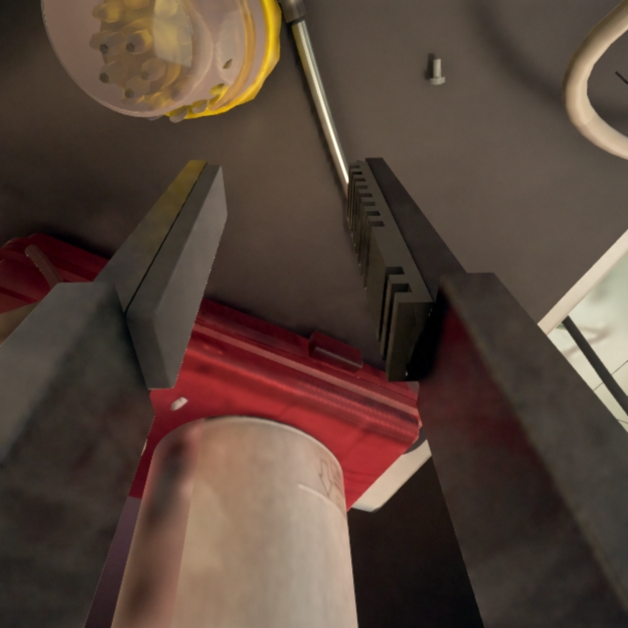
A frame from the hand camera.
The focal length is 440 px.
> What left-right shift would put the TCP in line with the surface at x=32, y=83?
left 96 millimeters
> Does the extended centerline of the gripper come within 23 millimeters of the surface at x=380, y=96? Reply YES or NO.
NO
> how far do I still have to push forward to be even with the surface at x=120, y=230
95 millimeters
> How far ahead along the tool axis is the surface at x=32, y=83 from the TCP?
95 millimeters
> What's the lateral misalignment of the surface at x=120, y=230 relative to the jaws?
left 79 millimeters
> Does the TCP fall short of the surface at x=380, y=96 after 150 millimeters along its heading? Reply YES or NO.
NO
